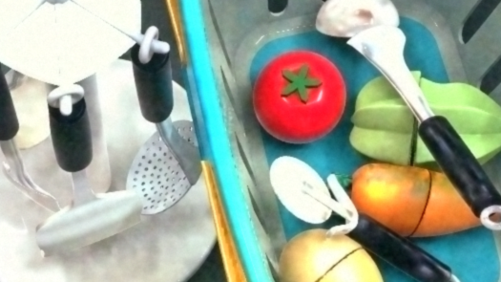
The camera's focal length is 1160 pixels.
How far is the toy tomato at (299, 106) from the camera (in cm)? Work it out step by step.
Actual size ≈ 4.6 cm
Edge pixels: (299, 50), (299, 143)
Size in the image = 143 - 50 = 93 px
Depth = focal length · actual size / size in the image = 1160 · 4.6 / 93 = 57.4 cm
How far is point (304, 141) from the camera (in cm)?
57.8
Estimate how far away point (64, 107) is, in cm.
39.7
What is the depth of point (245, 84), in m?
0.607
